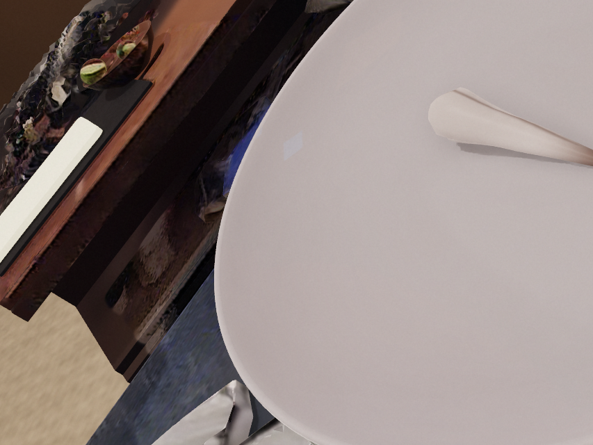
the surface at (x=539, y=253) depth (from camera) (millimetres):
279
spatial distance the surface at (x=321, y=129) to the white slab at (x=14, y=212) (millimetres):
1215
farther from viewpoint the surface at (x=321, y=129) vs the surface at (x=18, y=160):
surface at (x=18, y=160)
the white slab at (x=14, y=212) depth from viewpoint (millimetres):
1460
depth to the surface at (x=520, y=257) (millimetres):
284
the surface at (x=493, y=188) depth value (millimetres):
316
the surface at (x=458, y=252) distance from lens (millimetres):
308
